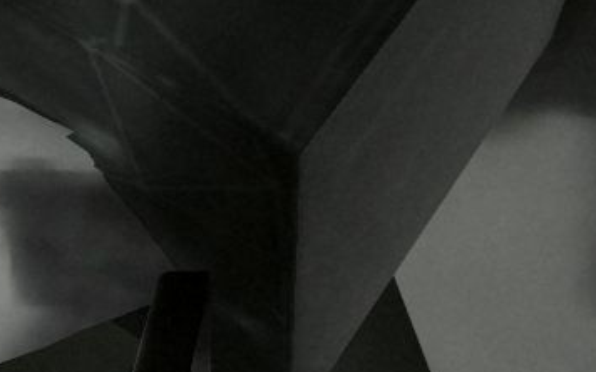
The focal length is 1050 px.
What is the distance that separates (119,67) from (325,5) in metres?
0.027

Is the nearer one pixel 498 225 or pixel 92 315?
pixel 92 315

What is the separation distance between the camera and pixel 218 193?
141 millimetres

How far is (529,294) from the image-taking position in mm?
375

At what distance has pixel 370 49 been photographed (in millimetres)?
129

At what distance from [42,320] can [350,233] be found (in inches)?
2.37

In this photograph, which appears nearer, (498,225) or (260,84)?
(260,84)

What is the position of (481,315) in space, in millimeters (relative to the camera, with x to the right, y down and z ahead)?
(71, 50, 409)

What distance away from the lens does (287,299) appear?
0.514 ft

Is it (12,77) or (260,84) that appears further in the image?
(12,77)

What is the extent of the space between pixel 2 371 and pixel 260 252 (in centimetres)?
17.0

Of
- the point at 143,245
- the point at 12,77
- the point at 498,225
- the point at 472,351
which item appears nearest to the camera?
the point at 12,77

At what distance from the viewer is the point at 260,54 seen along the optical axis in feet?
0.419

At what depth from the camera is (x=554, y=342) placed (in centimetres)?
39.1

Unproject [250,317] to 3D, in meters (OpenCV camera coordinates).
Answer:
(-0.008, 0.022, 0.172)

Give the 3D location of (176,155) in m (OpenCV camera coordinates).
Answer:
(-0.016, -0.004, 0.140)

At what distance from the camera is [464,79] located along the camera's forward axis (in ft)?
0.624

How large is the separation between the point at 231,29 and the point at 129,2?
0.045 ft

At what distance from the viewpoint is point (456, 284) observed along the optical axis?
15.76 inches

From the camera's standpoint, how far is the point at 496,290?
0.387 meters

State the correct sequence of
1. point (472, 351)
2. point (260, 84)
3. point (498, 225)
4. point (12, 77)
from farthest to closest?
point (472, 351)
point (498, 225)
point (12, 77)
point (260, 84)

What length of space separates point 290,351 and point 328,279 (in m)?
0.014

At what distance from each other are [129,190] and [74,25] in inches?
1.43
